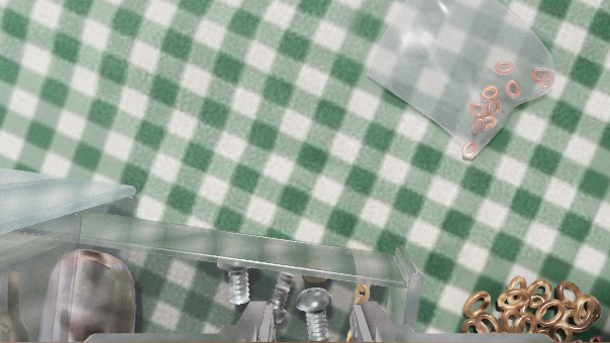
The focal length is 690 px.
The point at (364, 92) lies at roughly 214 mm from the camera.
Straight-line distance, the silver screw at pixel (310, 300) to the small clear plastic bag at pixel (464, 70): 82 mm.
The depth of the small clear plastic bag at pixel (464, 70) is 207 mm.
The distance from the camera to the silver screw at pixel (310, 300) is 203 mm.
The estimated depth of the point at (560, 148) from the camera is 212 mm.
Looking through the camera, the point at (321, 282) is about 208 mm away.
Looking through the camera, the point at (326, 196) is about 216 mm away.
